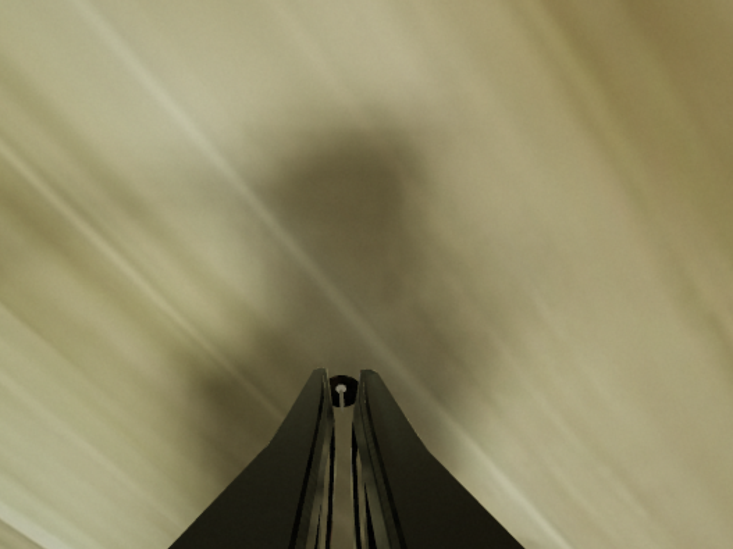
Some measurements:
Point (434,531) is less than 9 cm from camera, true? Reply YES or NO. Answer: YES.
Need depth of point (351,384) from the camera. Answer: Around 9.7 cm.
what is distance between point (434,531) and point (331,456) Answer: Around 4.5 cm.
